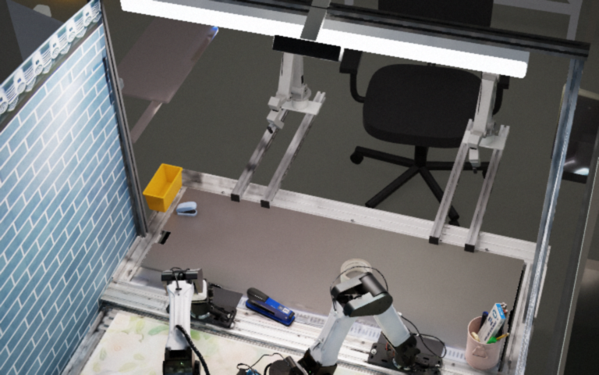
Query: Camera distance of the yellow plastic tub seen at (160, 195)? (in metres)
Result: The camera is 3.28 m from the yellow plastic tub seen at (160, 195).
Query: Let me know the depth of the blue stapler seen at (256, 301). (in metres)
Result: The blue stapler seen at (256, 301) sits about 2.88 m away.
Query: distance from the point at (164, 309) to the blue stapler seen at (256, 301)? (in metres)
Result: 0.28 m
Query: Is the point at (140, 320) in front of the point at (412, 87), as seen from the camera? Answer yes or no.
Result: Yes.
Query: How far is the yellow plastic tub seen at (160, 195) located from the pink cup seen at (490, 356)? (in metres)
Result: I'd say 1.22 m.
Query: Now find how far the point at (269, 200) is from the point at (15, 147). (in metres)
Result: Somewhere around 1.05 m.
